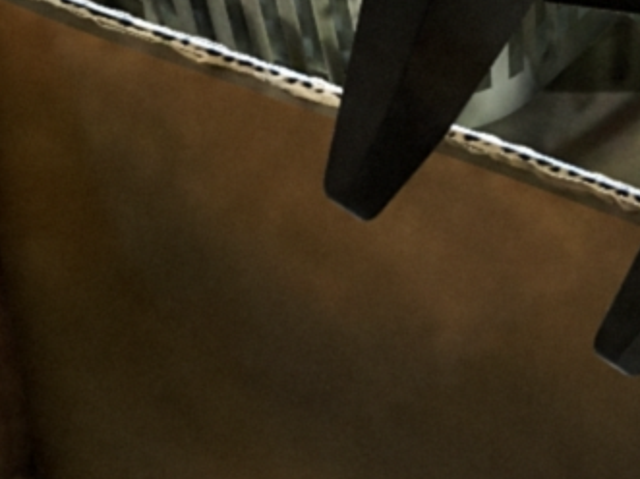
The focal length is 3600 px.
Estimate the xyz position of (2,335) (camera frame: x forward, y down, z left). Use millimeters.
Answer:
(610, 16, 53)

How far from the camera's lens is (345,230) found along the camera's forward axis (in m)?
0.55

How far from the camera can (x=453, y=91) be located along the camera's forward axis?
1.531ft

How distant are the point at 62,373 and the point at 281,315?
59 millimetres

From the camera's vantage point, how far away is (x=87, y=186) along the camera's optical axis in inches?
22.84

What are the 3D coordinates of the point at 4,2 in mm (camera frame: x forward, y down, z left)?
(569, -37, 49)

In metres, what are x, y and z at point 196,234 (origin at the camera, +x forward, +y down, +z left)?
(0.569, -0.001, 0.019)

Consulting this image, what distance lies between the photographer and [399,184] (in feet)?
1.53

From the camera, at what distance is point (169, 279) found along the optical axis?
579 mm

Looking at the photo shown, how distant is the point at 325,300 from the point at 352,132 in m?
0.10

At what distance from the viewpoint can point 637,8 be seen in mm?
1520

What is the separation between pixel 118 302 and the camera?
59.1cm

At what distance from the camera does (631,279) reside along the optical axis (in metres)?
0.44

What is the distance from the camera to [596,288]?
0.51 metres
